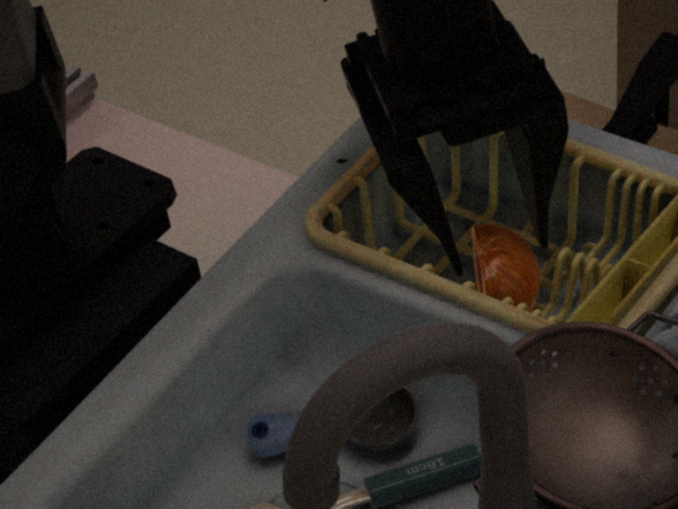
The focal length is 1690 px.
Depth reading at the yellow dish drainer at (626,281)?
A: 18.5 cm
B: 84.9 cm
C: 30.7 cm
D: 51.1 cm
B
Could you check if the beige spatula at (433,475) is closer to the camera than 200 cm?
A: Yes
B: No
A
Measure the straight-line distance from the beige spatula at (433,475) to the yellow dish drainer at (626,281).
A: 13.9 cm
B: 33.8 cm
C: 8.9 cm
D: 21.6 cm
A
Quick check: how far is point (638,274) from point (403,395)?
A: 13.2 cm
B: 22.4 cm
A
